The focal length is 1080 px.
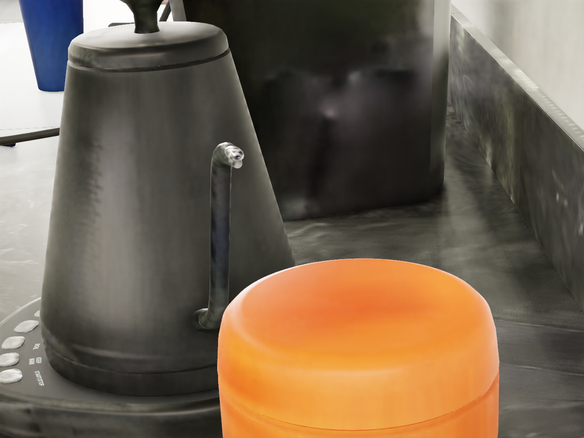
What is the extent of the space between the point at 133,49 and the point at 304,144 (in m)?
0.34

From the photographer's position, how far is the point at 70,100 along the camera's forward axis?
1.738 feet

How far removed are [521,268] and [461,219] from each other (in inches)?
4.16

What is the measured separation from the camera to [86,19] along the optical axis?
1.90 metres

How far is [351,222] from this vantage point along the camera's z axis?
2.774 feet

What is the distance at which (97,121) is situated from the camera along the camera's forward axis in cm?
51.6

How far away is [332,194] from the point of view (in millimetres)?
857

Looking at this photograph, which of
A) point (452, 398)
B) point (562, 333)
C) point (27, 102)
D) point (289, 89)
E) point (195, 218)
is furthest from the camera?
point (27, 102)

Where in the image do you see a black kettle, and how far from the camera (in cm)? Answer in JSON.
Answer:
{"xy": [133, 240], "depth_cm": 51.8}

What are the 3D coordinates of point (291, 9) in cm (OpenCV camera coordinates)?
(0.0, -15.3, 79.3)

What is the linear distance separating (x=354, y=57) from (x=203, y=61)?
1.032 ft

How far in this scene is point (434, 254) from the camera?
77.3 centimetres

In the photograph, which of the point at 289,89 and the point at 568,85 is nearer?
the point at 568,85

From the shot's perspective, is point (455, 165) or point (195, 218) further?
point (455, 165)

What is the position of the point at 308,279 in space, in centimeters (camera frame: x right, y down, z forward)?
(0.5, 1.6, 29.5)

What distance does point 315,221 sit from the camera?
0.85 metres

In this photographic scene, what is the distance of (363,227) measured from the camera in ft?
2.73

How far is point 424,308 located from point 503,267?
1.590 feet

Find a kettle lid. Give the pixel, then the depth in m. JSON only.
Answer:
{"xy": [161, 49], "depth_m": 0.509}
